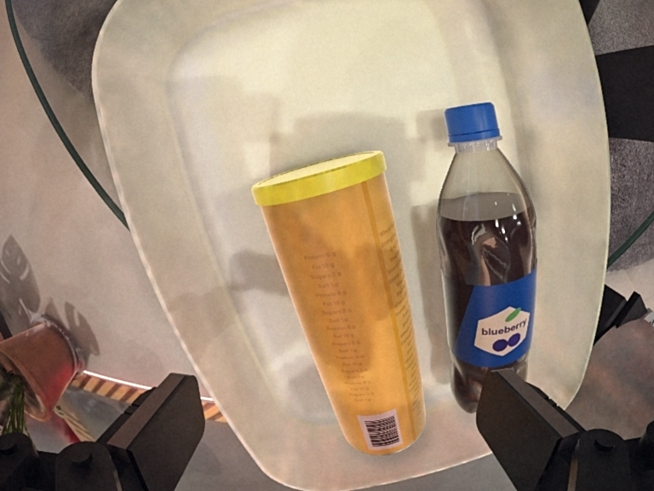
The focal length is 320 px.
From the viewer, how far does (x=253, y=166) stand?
0.196 meters

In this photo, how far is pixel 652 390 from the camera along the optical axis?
0.548 ft

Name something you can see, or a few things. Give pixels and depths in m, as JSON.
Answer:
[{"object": "orange chips can", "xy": [335, 281], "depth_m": 0.147}, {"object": "blueberry drink bottle", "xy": [491, 308], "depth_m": 0.163}]

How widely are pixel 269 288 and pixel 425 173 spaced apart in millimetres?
134

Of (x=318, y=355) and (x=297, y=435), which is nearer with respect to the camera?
(x=318, y=355)

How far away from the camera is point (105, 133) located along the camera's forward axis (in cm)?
11.6

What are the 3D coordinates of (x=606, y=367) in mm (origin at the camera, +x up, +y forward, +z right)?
(-130, 228, 298)

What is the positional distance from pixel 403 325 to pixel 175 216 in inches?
5.66

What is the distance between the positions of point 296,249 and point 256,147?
84mm

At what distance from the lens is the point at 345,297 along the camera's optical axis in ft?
0.491

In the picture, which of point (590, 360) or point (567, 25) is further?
point (590, 360)

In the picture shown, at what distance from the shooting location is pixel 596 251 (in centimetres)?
14.7

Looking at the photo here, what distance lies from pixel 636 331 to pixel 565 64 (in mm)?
309

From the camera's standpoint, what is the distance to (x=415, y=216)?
208 mm

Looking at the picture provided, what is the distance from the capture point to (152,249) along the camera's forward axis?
14.2cm

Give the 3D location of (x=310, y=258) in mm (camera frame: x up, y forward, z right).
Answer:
(-6, 145, -8)

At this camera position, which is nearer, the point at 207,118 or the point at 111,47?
the point at 111,47

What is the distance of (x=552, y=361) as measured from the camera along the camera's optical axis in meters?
0.207
